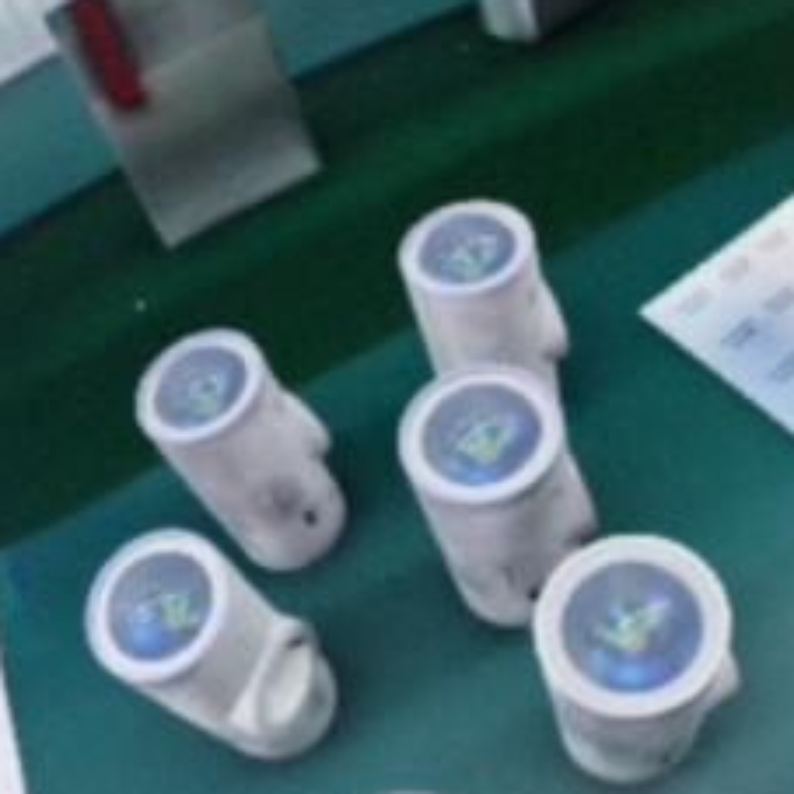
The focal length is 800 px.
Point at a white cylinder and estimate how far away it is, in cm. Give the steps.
Pixel: (491, 466)
Endpoints: (430, 526), (572, 462)
Apparent size = √((572 − 430)² + (526 − 462)²) = 156 px
Physical size ≈ 4.6 cm
Depth = focal length × physical size ÷ apparent size = 800 × 4.6 ÷ 156 = 23.6 cm
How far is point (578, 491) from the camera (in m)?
0.245
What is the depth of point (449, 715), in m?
0.269
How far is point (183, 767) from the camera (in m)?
0.272
